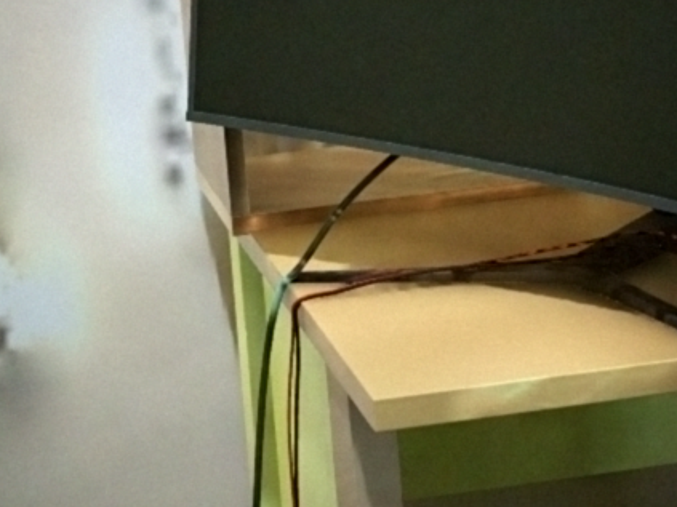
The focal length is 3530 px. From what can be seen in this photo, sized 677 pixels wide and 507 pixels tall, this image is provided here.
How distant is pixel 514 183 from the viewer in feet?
11.697

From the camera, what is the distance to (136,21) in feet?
12.228

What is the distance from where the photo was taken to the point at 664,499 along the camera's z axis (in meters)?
3.976

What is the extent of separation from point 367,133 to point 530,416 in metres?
0.625

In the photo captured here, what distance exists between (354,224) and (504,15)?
45.0 cm

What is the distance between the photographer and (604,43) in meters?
3.052

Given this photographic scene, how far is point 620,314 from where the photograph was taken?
10.341ft

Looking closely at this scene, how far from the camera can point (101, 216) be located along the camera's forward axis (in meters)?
3.769

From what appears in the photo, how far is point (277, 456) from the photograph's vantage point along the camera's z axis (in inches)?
145.88

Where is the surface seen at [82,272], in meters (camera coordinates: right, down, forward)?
(-0.275, 0.021, 3.780)

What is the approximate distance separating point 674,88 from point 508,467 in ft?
2.879

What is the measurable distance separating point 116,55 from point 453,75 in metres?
0.652

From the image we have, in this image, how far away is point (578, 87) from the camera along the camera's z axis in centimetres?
308.0

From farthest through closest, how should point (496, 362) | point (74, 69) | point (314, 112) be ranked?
point (74, 69)
point (314, 112)
point (496, 362)

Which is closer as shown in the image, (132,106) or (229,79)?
(229,79)

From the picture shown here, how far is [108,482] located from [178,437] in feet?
0.298

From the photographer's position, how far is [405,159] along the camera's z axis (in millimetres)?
3695

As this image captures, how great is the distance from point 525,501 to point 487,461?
0.181 meters

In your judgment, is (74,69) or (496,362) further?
(74,69)

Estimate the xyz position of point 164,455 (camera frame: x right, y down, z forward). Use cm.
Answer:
(-19.0, 22.0, 384.6)

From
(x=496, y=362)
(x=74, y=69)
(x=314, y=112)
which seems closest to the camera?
(x=496, y=362)

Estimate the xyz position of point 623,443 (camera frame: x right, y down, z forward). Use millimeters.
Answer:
(307, 206, 3805)
